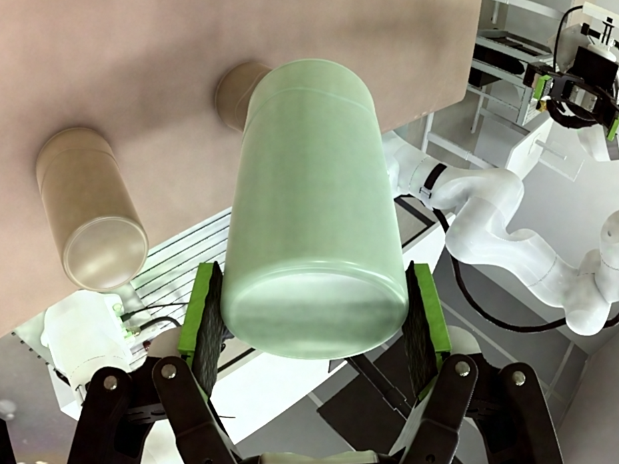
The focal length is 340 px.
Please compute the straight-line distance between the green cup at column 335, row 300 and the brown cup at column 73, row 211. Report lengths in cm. ~19.0 centimeters
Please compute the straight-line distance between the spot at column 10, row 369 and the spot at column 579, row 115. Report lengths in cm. ~220.4 centimeters
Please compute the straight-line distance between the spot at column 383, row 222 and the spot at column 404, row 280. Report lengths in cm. ~2.1 centimeters
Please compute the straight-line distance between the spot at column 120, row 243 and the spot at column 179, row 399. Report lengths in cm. ~16.7 centimeters
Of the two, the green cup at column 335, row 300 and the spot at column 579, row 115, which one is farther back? The spot at column 579, row 115 is the farther one.
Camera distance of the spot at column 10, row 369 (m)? It's 1.162 meters away.
